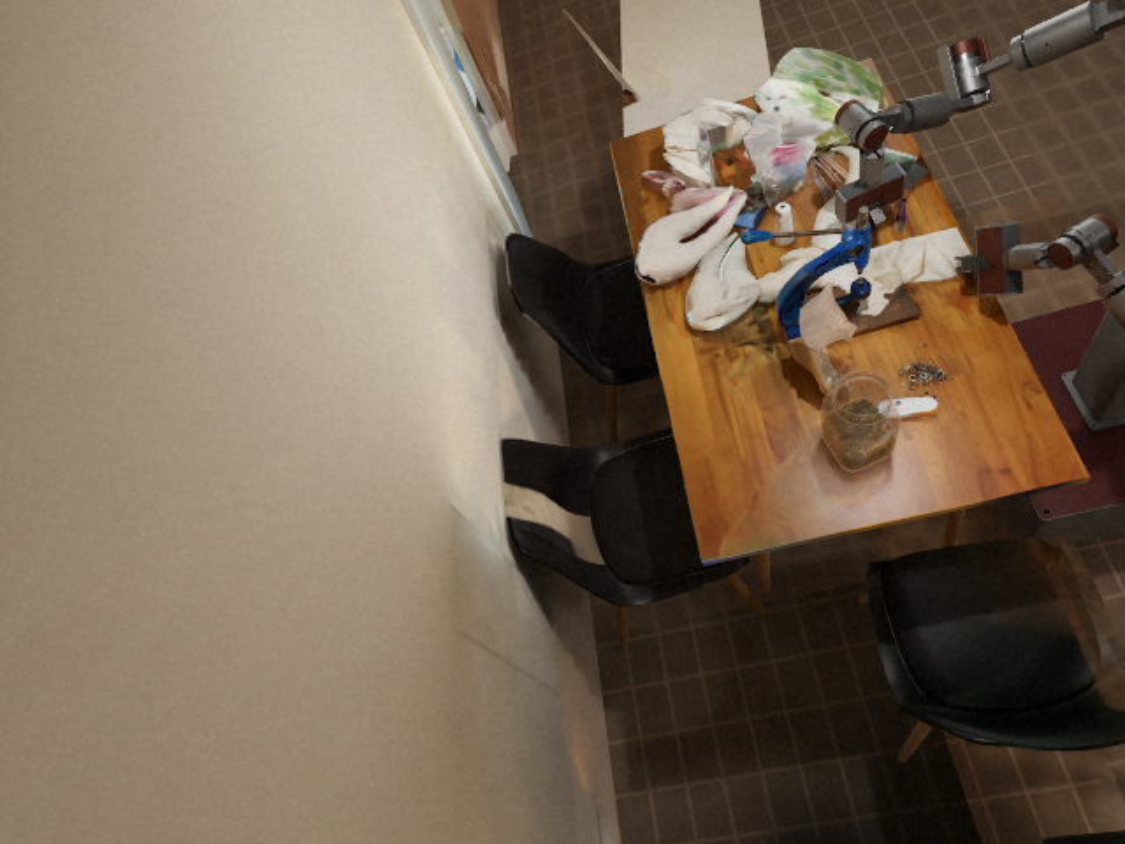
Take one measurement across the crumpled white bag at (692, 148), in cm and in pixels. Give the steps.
Actual size ≈ 22.7 cm
Opposite edges: (676, 175), (718, 107)
Size in pixels = √((718 − 676)² + (175 − 107)²) = 80 px
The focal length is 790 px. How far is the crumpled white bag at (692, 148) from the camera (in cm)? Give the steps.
Depth = focal length × actual size ÷ size in pixels = 790 × 22.7 ÷ 80 = 224.2 cm
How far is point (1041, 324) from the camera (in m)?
2.209
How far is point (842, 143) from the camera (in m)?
2.068
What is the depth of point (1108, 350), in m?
1.872
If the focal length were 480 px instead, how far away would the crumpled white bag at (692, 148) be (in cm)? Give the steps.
Depth = focal length × actual size ÷ size in pixels = 480 × 22.7 ÷ 80 = 136.2 cm
